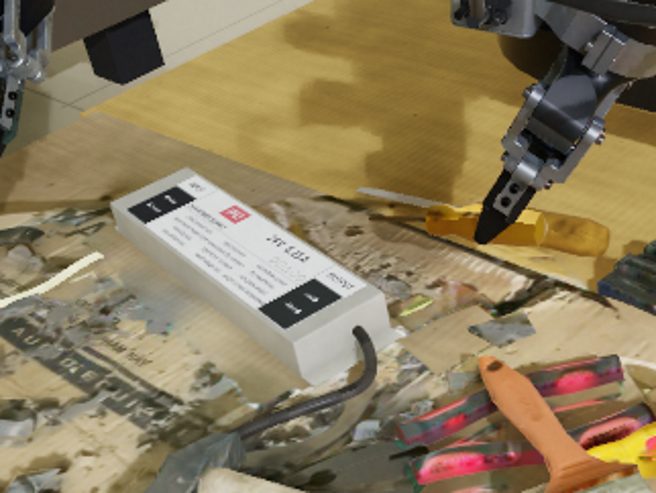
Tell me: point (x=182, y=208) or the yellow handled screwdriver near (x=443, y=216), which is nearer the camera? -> the yellow handled screwdriver near (x=443, y=216)
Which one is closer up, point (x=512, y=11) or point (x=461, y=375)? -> point (x=512, y=11)
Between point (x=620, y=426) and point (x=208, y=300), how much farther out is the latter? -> approx. 17.7 cm
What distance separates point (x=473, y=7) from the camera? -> approx. 47.5 cm
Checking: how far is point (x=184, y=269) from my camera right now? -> approx. 71.1 cm
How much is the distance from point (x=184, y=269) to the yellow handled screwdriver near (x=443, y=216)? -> approx. 18.5 cm
